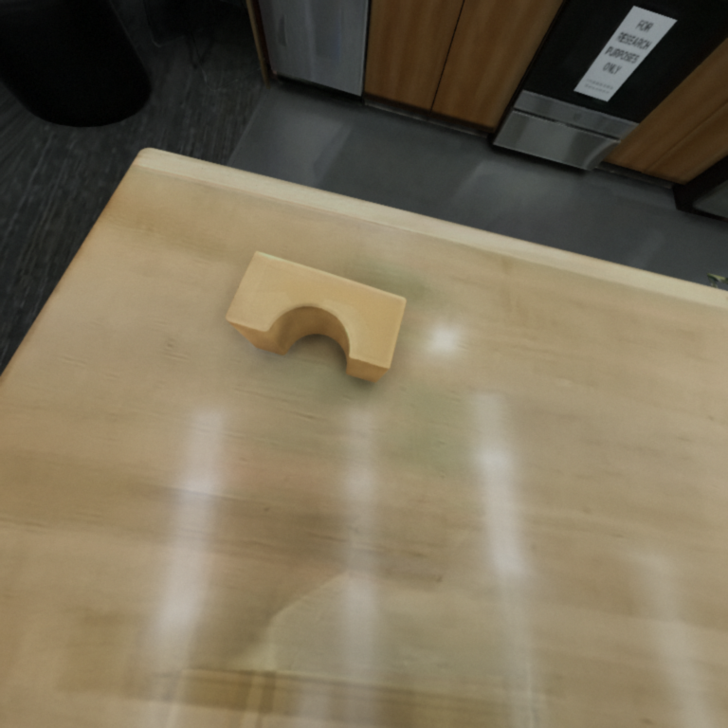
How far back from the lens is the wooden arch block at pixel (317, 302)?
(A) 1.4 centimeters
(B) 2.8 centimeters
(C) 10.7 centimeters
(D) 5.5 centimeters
C

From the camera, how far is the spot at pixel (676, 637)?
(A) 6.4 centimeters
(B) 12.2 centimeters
B

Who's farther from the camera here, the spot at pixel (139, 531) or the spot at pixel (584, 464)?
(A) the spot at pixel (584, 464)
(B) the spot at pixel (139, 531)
A

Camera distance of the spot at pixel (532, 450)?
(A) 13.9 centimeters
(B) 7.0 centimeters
A

